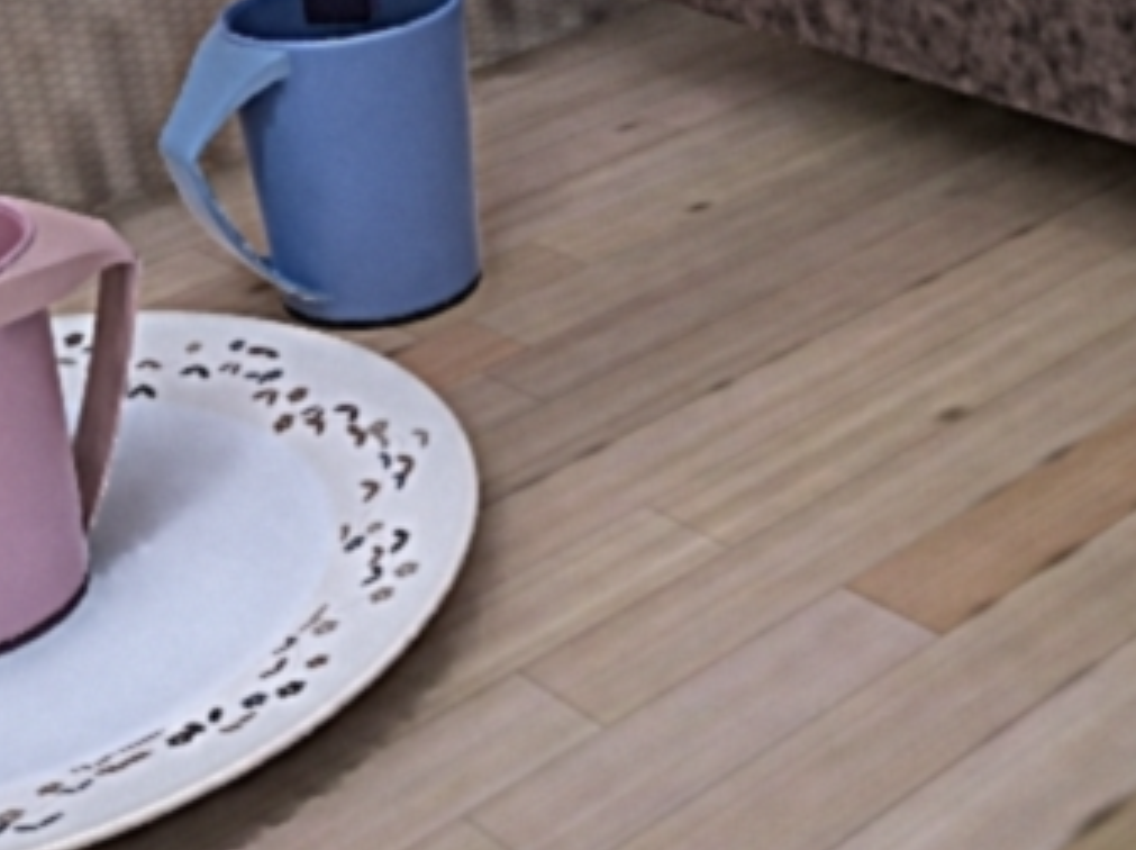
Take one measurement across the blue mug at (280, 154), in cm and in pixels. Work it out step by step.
Real size ≈ 10.0 cm
Endpoints: (165, 162), (474, 142)
Apparent size = √((474 − 165)² + (162 − 142)²) = 310 px
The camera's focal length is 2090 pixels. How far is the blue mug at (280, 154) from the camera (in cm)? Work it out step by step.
Depth = focal length × real size / apparent size = 2090 × 10.0 / 310 = 67.4 cm
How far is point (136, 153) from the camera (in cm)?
79.2
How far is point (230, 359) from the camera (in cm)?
62.8
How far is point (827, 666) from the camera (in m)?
0.489
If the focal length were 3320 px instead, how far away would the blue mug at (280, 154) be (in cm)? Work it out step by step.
Depth = focal length × real size / apparent size = 3320 × 10.0 / 310 = 107.1 cm
